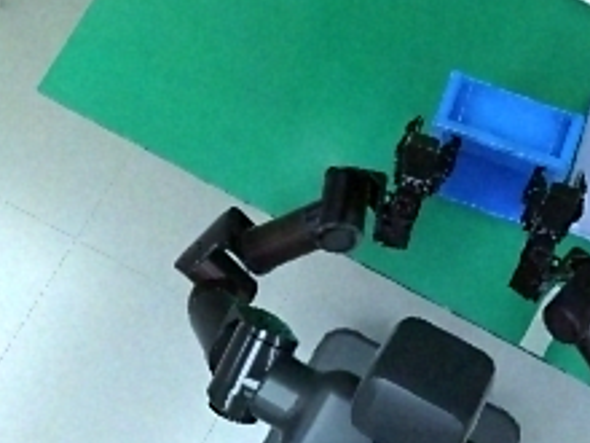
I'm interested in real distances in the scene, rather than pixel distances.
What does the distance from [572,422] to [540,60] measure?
112.5 cm

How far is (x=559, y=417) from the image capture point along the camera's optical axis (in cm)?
265.5

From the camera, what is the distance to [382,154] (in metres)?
2.00

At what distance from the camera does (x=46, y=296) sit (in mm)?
2859

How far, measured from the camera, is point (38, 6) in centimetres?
308.8

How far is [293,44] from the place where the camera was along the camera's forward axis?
2.08 m

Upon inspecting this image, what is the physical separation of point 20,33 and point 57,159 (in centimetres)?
40.6

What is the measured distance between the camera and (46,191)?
2938 mm

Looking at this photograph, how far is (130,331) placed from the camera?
2.81 m

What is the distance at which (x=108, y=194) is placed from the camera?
2.92m

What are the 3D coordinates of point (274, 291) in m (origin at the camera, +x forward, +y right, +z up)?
(2.812, -0.053, -0.199)

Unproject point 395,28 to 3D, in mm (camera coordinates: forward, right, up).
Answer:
(2069, 213, 401)

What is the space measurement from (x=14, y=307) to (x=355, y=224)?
1626mm

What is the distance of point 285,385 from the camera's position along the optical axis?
1344mm

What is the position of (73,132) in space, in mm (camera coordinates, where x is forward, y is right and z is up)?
(2978, -625, 250)
